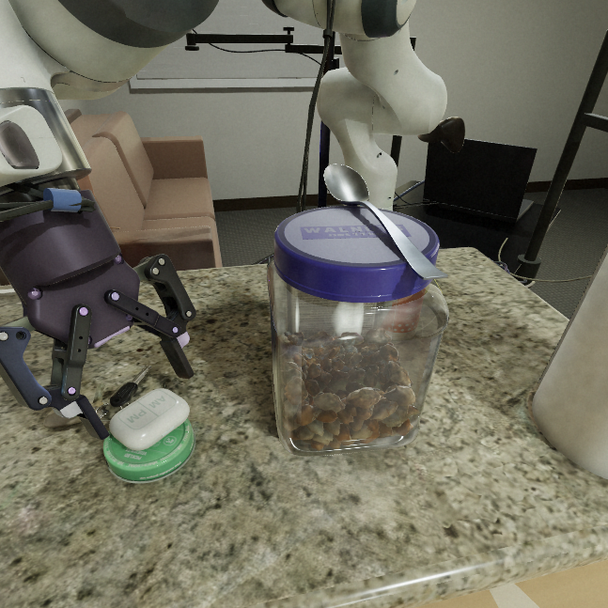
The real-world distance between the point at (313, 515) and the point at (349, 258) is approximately 19 cm.
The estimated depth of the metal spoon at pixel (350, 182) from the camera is 37 cm.
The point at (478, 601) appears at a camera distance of 31 cm.
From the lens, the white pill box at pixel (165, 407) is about 33 cm away.
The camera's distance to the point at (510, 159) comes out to 138 cm.
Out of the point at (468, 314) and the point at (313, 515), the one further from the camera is the point at (468, 314).
